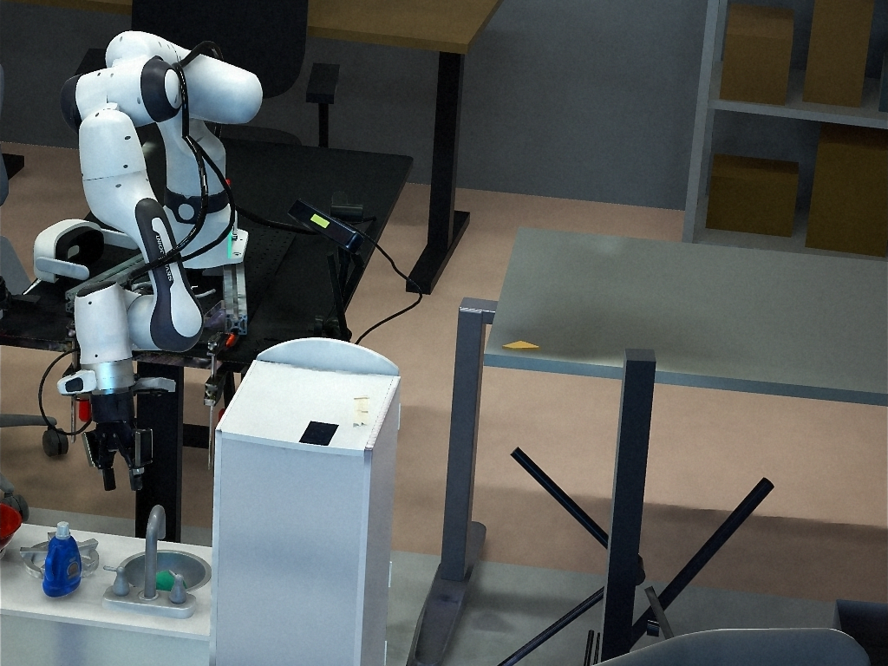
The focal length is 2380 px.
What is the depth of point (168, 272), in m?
4.004
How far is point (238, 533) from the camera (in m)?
3.899
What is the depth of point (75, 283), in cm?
455.4
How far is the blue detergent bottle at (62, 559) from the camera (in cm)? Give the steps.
True size ~ 10.0 cm
Edge pixels: (62, 539), (62, 596)
Size in the image = 596 - 539 = 57 px
Depth = focal length * true size / size in the image = 2380 * 10.0 / 57 = 417.5 cm
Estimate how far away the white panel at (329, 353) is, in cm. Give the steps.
True size ~ 20.9 cm
Edge pixels: (270, 347), (391, 360)
Size in the image = sqrt((391 - 270)**2 + (360 - 347)**2) = 122 px
Depth = focal length * true size / size in the image = 2380 * 20.9 / 122 = 407.7 cm
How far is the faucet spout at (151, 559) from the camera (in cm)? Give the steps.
True size ~ 15.8 cm
Edge pixels: (147, 597), (159, 504)
Size in the image = sqrt((159 - 147)**2 + (597 - 504)**2) = 94 px
Depth = focal length * true size / size in the image = 2380 * 15.8 / 94 = 400.0 cm
